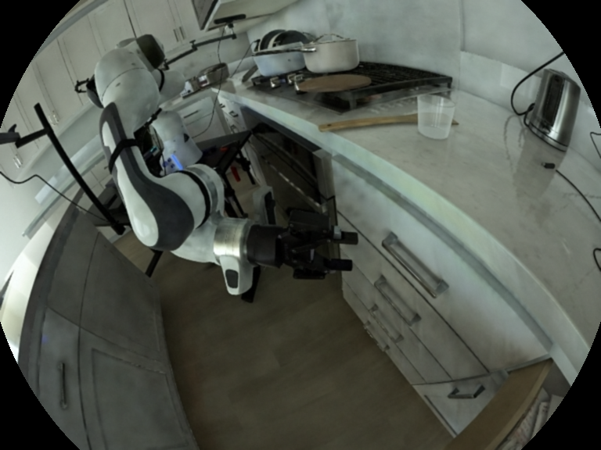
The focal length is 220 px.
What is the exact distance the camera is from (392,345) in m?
0.656

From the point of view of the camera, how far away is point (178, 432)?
1.755 feet

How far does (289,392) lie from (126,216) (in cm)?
109.7

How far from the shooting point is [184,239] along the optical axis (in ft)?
0.865

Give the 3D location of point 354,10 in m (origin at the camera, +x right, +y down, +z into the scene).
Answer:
(0.255, -1.023, 0.651)

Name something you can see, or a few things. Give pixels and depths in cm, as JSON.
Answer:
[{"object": "clear cup", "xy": [430, 105], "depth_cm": 26.2}, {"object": "white saucepan", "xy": [313, 56], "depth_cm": 57.0}, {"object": "stove grate", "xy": [390, 83], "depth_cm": 42.0}, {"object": "drawer", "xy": [368, 291], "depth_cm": 63.6}]

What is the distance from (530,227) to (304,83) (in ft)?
1.843

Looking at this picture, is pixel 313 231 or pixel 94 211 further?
pixel 94 211

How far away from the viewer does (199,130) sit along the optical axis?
1.741 metres

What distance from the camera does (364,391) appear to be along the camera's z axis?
29.77 inches

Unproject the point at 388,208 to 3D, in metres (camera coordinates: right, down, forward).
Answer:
(0.152, -0.028, 0.354)

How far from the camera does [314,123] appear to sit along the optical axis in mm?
412

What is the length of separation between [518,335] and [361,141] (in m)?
0.385

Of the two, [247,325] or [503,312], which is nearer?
[503,312]

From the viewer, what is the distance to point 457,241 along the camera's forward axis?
10.09 inches

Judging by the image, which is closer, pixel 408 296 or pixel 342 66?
pixel 408 296

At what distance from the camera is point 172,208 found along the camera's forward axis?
0.765 feet

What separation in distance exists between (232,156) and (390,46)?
33.25 inches
